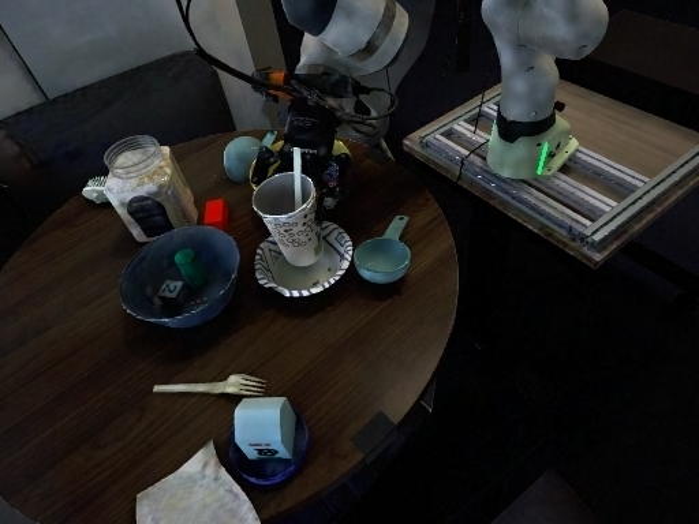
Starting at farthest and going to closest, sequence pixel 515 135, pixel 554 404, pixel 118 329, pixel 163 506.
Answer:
pixel 554 404 → pixel 515 135 → pixel 118 329 → pixel 163 506

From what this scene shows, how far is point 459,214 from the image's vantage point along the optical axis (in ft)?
7.50

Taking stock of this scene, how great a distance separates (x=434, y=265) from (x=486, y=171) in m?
0.52

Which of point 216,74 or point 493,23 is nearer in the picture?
point 493,23

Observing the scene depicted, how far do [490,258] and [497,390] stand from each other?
2.011 feet

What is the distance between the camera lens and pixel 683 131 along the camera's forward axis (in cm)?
119.0

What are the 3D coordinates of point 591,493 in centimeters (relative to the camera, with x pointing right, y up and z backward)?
(73.5, -70.2, -143.5)

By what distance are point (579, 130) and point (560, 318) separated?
2.792 ft

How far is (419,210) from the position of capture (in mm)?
785

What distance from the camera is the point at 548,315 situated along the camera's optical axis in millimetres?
1859

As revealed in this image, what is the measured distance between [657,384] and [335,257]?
4.816 ft

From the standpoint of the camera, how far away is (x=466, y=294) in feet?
5.04

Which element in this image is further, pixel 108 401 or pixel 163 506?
pixel 108 401

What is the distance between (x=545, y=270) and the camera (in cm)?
200.4

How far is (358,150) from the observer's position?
913mm

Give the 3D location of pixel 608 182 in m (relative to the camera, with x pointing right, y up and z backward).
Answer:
(0.598, 0.185, -1.094)

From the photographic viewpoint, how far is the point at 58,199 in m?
1.91
